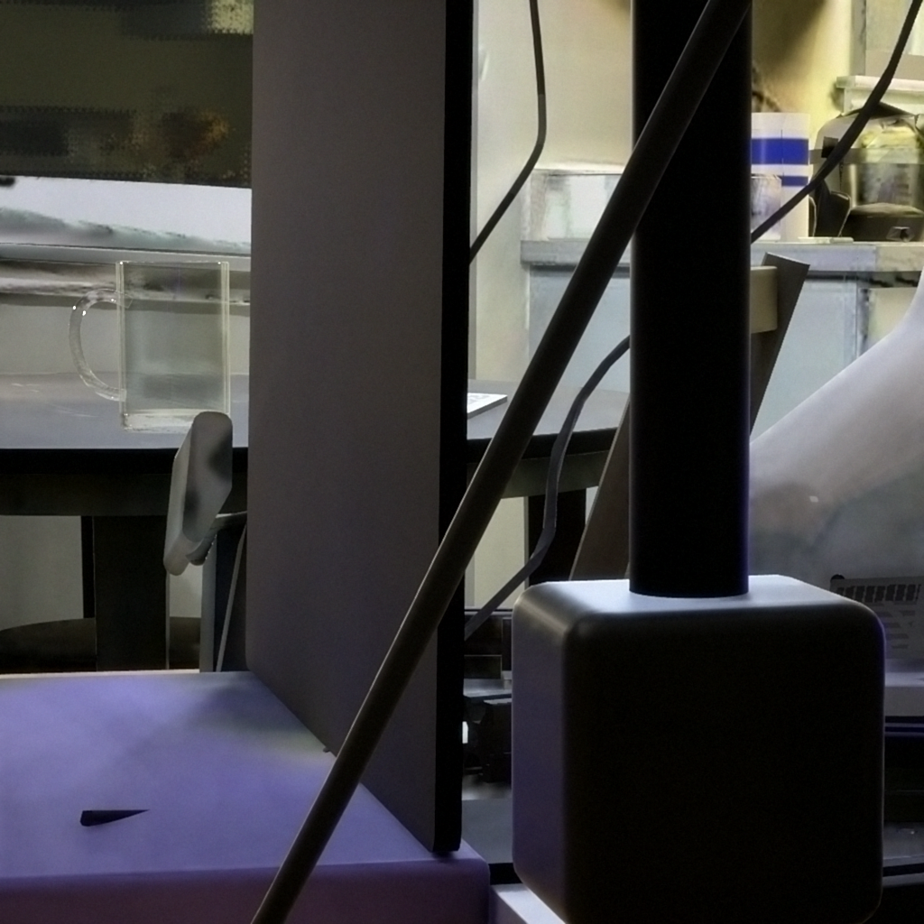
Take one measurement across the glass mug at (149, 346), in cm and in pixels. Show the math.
Real size ≈ 15.3 cm
Edge pixels: (149, 261), (149, 432)
Size in pixels = 432 - 261 = 171 px
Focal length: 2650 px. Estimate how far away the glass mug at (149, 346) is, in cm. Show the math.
Depth = focal length × real size / size in pixels = 2650 × 15.3 / 171 = 237.1 cm
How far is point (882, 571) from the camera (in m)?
0.77
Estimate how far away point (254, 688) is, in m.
0.95
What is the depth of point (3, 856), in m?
0.68
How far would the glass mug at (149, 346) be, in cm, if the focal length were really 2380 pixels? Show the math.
Depth = focal length × real size / size in pixels = 2380 × 15.3 / 171 = 212.9 cm
